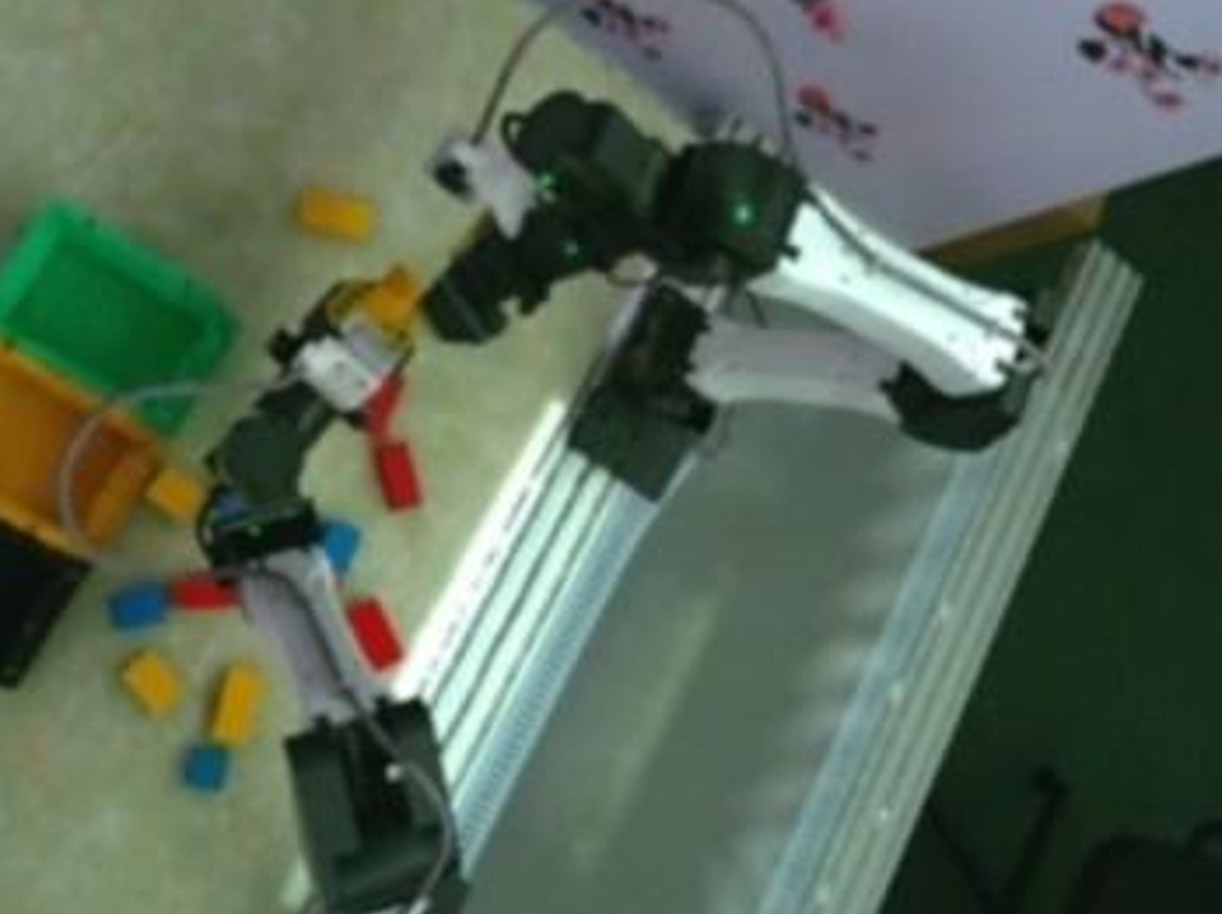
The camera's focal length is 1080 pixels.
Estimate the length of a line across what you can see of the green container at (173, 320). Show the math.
True size ≈ 18.3 cm
Edge pixels: (11, 258), (209, 376)
Apparent size = √((209 − 11)² + (376 − 258)²) = 230 px
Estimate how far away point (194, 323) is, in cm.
97.6
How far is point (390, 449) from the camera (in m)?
1.011
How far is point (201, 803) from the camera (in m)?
0.969
